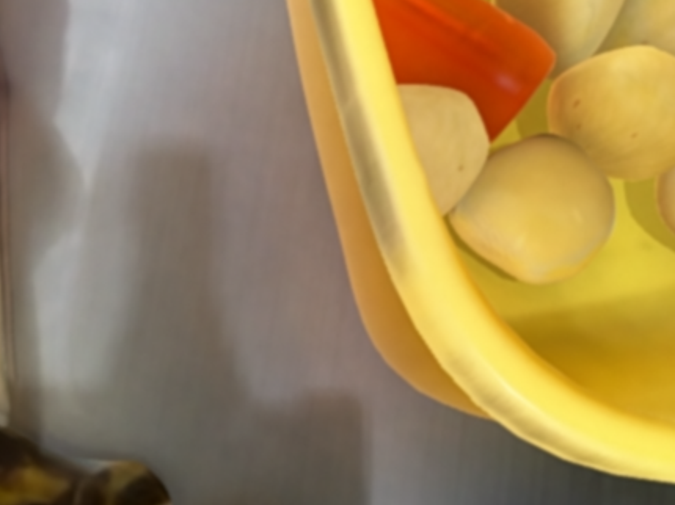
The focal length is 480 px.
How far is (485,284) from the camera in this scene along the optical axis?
0.18 meters

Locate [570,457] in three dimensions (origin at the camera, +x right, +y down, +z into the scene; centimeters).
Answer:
(2.8, 2.8, 6.7)

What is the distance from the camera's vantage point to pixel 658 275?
0.19 m

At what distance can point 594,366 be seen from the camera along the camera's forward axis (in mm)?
151

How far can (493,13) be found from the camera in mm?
174

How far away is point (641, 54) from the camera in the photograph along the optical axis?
0.574ft

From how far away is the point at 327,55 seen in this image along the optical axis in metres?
0.08

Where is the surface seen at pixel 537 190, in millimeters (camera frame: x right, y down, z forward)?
(49, -12, 161)

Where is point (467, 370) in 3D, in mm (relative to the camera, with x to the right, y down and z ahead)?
(15, 17, 66)

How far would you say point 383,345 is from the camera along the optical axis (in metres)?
0.11

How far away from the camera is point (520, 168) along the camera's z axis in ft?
0.54

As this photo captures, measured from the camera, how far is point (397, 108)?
75 mm
